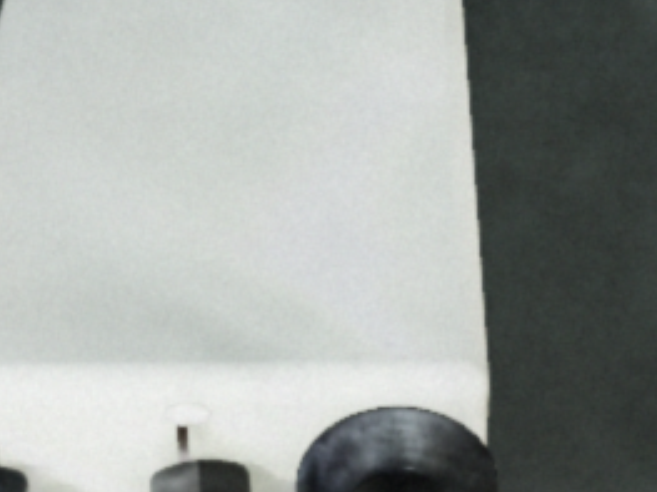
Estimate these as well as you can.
Q: Find the distance between the toy sharpening steel @ column 353, row 485 and the camera.
A: Roughly 21.9 centimetres from the viewpoint.
Q: I need to know which is nearer the camera, the point at column 350, row 121 or the point at column 493, row 111.
A: Pretty sure it's the point at column 350, row 121.
Q: What depth does the camera see the point at column 228, row 28 at?
A: Roughly 28.9 centimetres from the viewpoint.
Q: Please give distance of the toy sharpening steel @ column 353, row 485 from the point at column 493, row 111.
A: ~14.6 centimetres
